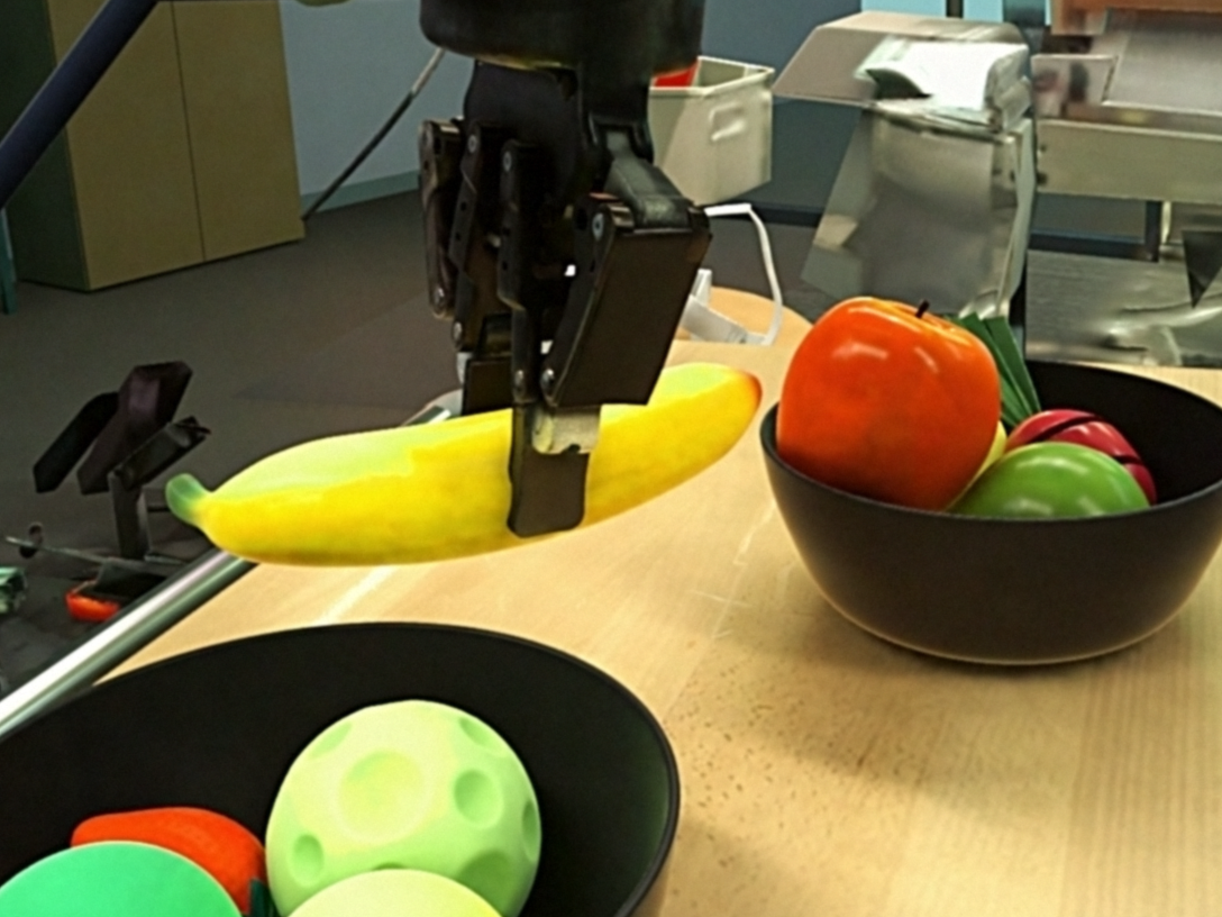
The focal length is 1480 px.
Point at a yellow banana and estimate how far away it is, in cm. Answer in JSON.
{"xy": [321, 504], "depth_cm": 38.9}
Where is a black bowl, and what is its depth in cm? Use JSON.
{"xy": [920, 597], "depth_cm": 47.5}
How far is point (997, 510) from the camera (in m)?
0.48
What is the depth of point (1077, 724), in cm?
46.0
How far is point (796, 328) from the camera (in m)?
1.28
